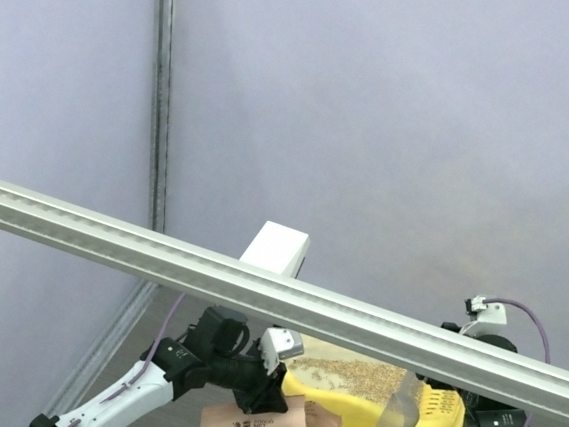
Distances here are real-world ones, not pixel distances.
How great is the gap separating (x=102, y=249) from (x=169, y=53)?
47.18 inches

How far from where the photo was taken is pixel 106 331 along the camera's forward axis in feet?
10.995

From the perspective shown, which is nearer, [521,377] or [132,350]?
[521,377]

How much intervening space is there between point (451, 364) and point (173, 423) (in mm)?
1317

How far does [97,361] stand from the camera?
3.254 meters

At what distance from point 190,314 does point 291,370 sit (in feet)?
0.776

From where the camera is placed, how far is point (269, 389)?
2730 mm

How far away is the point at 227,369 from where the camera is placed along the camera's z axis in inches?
105.81

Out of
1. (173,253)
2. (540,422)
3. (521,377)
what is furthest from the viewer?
(540,422)

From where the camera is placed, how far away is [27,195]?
6.681ft

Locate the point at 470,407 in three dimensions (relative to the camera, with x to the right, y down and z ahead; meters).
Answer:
(0.260, 0.272, 2.489)

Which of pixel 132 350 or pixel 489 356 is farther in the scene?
pixel 132 350

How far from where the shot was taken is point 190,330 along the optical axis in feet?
8.741

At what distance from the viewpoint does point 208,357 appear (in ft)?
8.684

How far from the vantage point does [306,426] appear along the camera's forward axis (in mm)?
2960

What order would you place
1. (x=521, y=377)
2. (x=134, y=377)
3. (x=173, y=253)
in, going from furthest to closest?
(x=134, y=377) > (x=173, y=253) > (x=521, y=377)

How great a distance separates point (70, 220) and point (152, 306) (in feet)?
4.472

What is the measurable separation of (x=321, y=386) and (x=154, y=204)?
0.491 metres

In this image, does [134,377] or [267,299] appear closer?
[267,299]

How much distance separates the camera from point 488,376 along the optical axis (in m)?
1.877

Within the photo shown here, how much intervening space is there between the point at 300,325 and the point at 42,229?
326 millimetres

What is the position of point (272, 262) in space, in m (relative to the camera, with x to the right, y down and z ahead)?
(-0.014, 0.054, 1.979)

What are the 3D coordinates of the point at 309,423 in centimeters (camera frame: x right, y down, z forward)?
(4.2, 34.9, 294.8)
